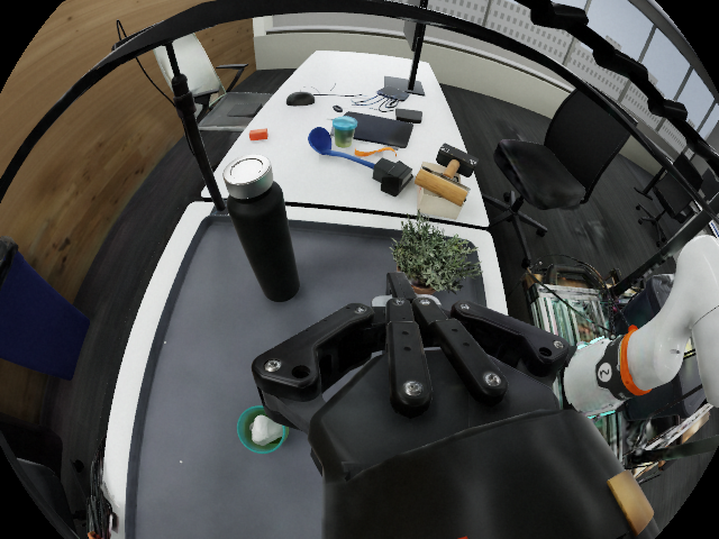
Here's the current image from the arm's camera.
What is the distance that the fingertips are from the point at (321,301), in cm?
33.3 centimeters

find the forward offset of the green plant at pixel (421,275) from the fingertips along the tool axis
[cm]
21.4 centimeters

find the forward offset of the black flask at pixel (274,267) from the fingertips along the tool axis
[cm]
20.8 centimeters

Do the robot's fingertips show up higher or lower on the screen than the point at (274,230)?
lower

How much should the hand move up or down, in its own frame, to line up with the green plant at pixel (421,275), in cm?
9.3 centimeters down

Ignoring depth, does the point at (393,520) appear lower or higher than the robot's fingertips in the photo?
lower

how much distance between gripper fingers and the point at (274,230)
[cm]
21.0 centimeters

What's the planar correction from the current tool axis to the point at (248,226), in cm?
14.4 centimeters left, then 0.4 centimeters up

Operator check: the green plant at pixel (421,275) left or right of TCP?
right

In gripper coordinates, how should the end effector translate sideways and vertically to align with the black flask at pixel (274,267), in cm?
13.4 centimeters left, then 7.3 centimeters down

